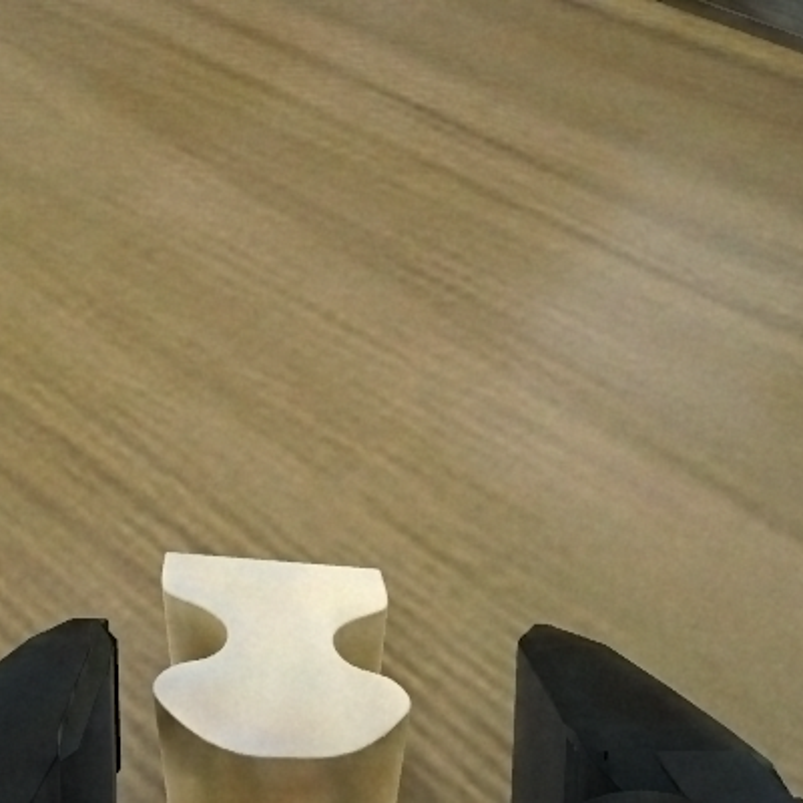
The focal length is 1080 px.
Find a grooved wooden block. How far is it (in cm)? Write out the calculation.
Pixel: (237, 725)
Opposite edges: (157, 677), (386, 677)
Span in pixels = 386 - 157 = 229 px
Real span ≈ 3.0 cm
Depth = focal length · real span / span in pixels = 1080 · 3.0 / 229 = 14.1 cm
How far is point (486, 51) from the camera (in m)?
0.328
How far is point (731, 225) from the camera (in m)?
0.274
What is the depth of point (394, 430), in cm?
22.9
